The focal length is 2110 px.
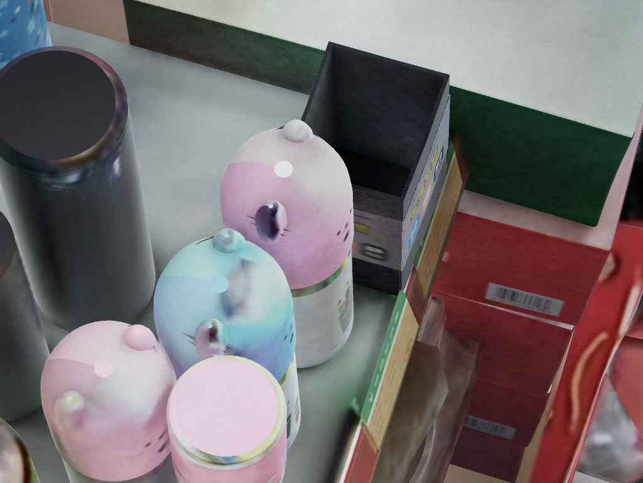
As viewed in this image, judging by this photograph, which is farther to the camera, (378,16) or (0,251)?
(378,16)

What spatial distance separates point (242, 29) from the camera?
107.0cm

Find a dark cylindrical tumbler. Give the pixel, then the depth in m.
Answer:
(80, 190), 0.907 m

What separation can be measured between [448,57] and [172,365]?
244 mm

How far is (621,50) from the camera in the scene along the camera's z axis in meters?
1.072

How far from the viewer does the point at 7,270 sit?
2.954 feet

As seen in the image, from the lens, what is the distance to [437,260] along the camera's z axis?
3.651 ft

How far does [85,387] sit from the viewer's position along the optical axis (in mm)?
870

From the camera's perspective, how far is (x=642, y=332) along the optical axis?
2.302m

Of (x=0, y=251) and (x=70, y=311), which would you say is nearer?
(x=0, y=251)

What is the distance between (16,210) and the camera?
943 mm

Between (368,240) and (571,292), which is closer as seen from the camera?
(368,240)

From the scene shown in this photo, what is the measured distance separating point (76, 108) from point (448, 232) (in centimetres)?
29.0

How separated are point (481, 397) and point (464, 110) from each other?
40.6 cm

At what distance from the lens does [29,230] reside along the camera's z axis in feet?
3.128

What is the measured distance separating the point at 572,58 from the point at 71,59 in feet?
0.934

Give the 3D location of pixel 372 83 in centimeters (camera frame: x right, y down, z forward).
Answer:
(2.5, -7.7, 102.5)

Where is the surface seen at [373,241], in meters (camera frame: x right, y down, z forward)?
(0.025, 0.000, 1.017)
